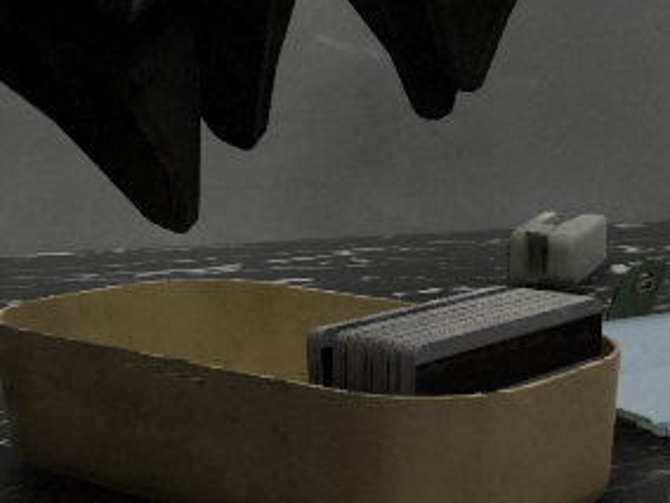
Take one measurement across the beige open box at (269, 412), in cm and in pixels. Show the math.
True span ≈ 17.8 cm
Opposite edges: (0, 374), (610, 462)
Span in the image = √((610 − 0)² + (462 − 374)²) = 616 px
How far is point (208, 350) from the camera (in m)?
0.492
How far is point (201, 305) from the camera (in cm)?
48.9
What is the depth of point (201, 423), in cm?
36.6
